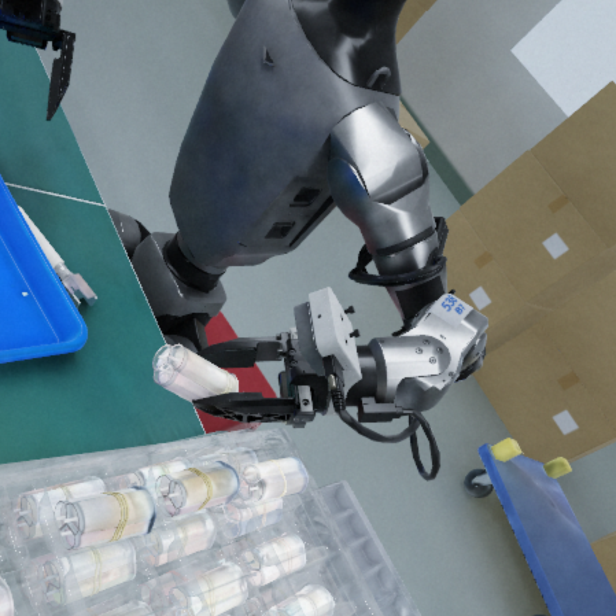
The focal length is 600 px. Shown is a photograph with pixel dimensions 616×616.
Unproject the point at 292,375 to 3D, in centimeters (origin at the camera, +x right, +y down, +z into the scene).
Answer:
(-1.6, 5.4, 44.2)

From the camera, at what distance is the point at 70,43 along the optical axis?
58.0 centimetres

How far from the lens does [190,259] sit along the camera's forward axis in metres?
0.811

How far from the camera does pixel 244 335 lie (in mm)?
2216

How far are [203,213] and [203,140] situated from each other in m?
0.081

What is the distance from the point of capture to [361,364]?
1.522 ft

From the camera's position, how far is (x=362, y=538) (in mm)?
1024

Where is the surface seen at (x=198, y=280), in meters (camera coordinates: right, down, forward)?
(-0.161, -0.031, 0.828)

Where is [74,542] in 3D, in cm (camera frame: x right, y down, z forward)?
(-15.7, 15.8, 35.7)

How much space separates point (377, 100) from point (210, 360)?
0.312 meters

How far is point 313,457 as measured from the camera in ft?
6.698

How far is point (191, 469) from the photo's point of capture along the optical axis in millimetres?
467

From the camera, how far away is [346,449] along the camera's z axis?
221.8 cm

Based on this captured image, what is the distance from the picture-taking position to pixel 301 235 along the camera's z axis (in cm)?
75.7
